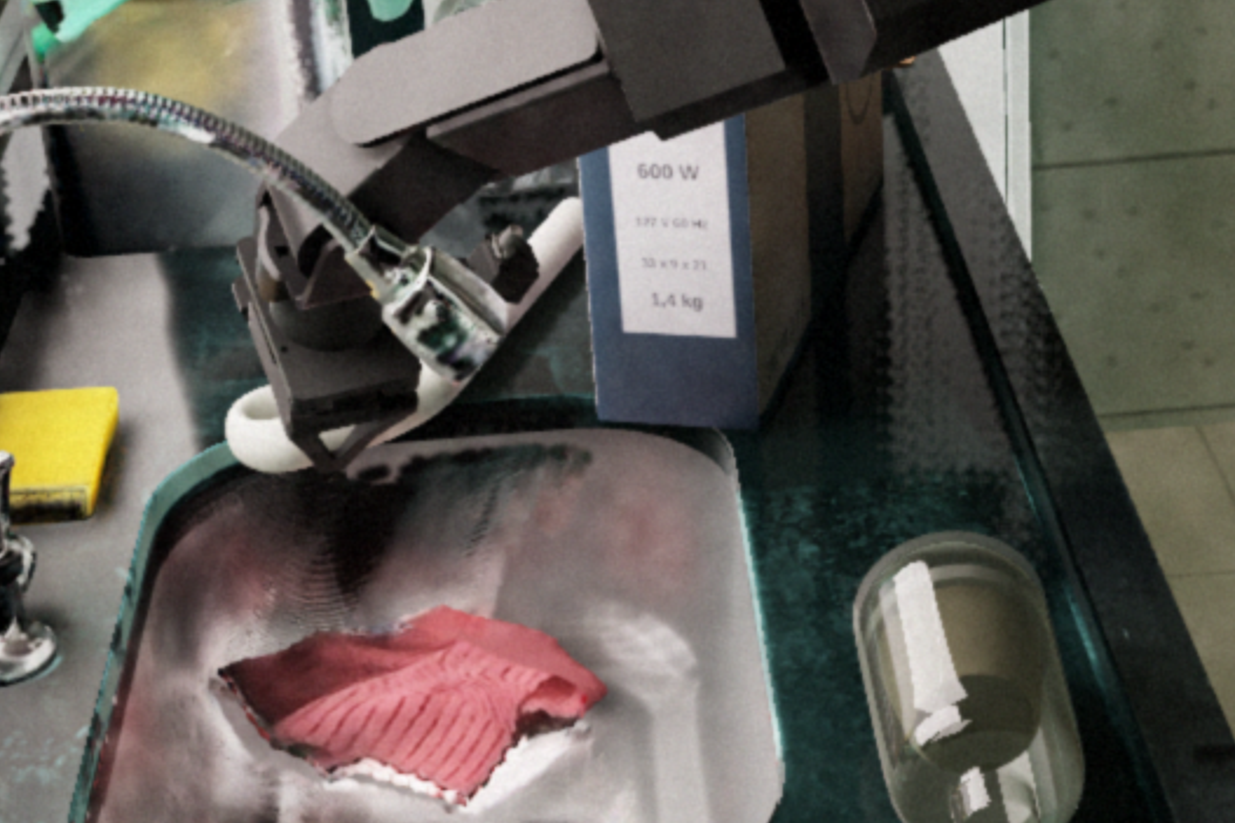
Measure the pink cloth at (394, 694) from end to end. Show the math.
Real size ≈ 18.7 cm
Edges: (228, 665), (573, 726)
Apparent size = √((573 - 228)² + (726 - 665)²) = 350 px
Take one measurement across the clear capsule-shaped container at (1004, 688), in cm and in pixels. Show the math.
Real size ≈ 7.8 cm
Edges: (872, 724), (1066, 678)
Apparent size = √((1066 - 872)² + (724 - 678)²) = 199 px
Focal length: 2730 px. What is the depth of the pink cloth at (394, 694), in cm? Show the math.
Distance = focal length × real size / apparent size = 2730 × 18.7 / 350 = 145.9 cm
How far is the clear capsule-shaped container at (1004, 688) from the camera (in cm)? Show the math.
Distance = focal length × real size / apparent size = 2730 × 7.8 / 199 = 107.0 cm
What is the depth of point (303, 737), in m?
1.424
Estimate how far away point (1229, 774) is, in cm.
107.6
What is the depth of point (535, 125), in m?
1.177
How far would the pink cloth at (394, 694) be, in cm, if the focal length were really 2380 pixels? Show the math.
Distance = focal length × real size / apparent size = 2380 × 18.7 / 350 = 127.2 cm
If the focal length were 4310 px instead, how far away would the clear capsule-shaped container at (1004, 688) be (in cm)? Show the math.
Distance = focal length × real size / apparent size = 4310 × 7.8 / 199 = 168.9 cm
